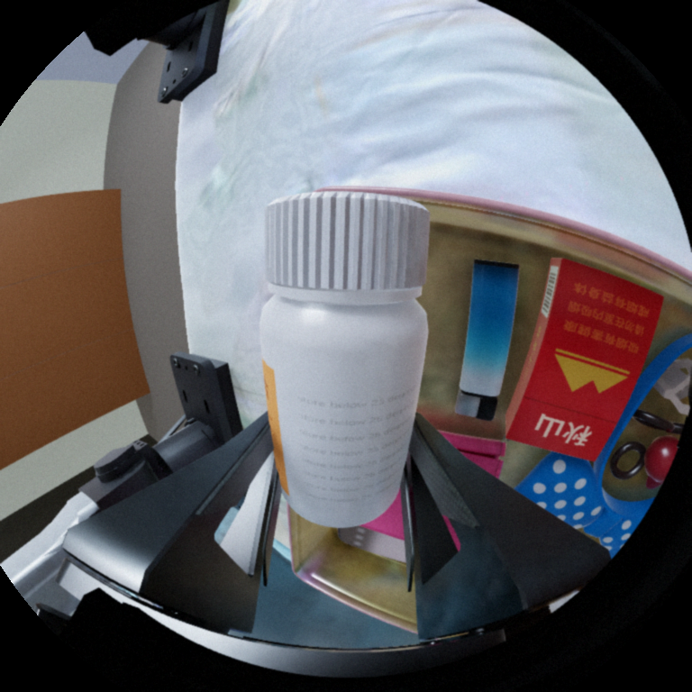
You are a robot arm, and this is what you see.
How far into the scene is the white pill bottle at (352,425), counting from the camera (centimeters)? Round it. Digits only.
7

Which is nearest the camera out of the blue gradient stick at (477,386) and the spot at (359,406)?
spot at (359,406)

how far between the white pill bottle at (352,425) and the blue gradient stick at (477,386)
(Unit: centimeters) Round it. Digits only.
9

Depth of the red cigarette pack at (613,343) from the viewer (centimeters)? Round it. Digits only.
8

